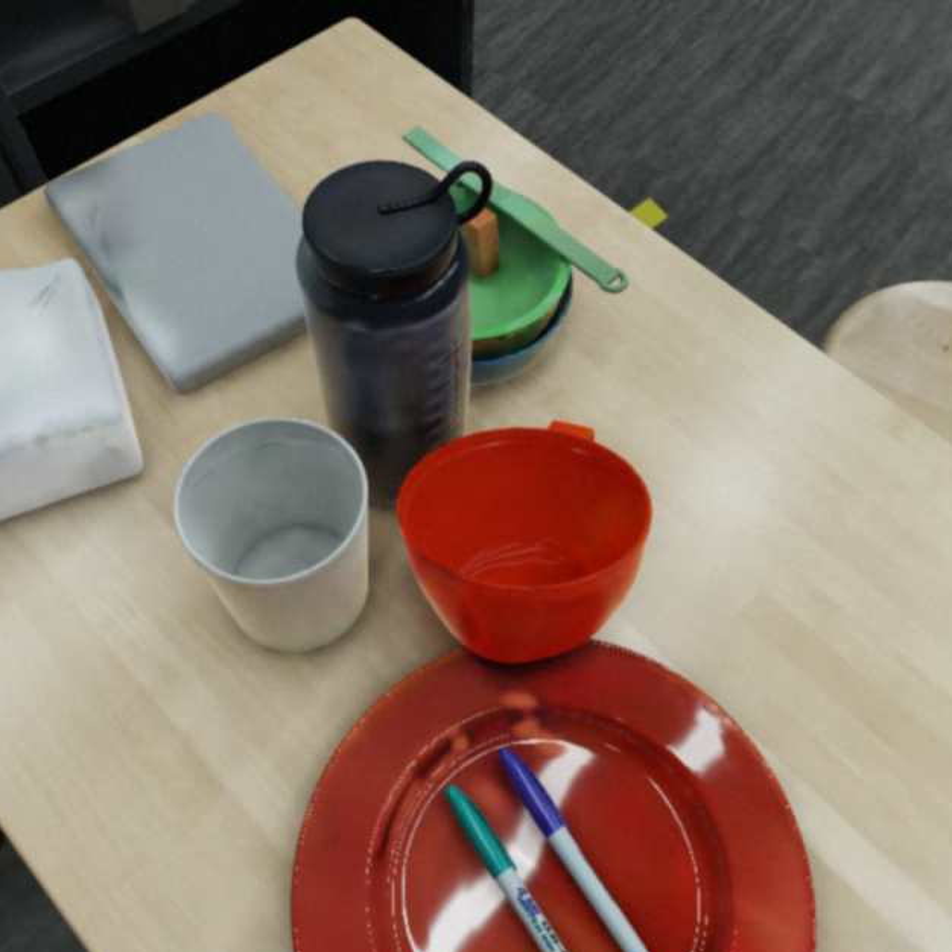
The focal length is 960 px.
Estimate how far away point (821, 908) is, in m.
0.508
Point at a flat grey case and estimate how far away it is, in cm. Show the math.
Location: (180, 260)
Edge pixels: (113, 300), (281, 188)
Span in the image = √((281 − 113)² + (300 − 188)²) = 202 px
Actual span ≈ 15.1 cm
Depth = focal length × actual span ÷ span in the image = 960 × 15.1 ÷ 202 = 71.8 cm
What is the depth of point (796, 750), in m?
0.549
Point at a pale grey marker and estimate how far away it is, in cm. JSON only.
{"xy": [522, 904], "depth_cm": 49.1}
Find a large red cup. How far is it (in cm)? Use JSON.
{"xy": [525, 528], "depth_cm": 60.3}
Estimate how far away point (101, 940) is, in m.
0.492
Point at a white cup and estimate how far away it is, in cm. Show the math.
Location: (269, 522)
Edge pixels: (270, 416), (270, 647)
Span in the image = 647 − 416 = 231 px
Actual span ≈ 13.6 cm
Depth = focal length × actual span ÷ span in the image = 960 × 13.6 ÷ 231 = 56.5 cm
